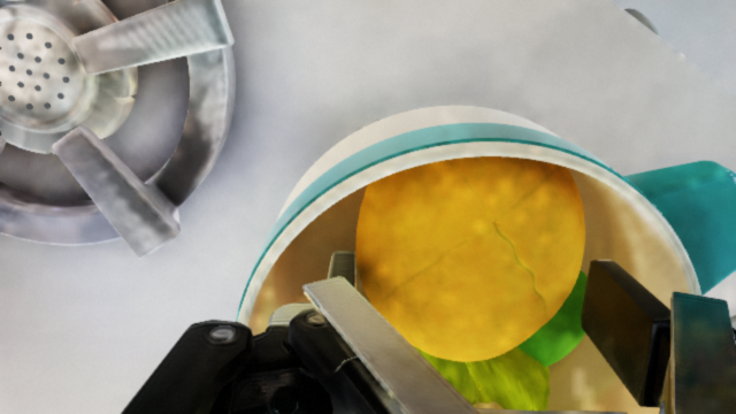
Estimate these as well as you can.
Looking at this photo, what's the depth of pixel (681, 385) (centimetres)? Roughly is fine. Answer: 9 cm
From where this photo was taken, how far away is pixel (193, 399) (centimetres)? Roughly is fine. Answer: 9 cm
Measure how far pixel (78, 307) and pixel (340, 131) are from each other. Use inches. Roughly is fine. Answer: 5 in
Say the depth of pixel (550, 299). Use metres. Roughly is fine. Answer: 0.14 m
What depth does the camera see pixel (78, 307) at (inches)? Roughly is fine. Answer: 9 in
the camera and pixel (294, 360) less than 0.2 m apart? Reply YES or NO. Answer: YES
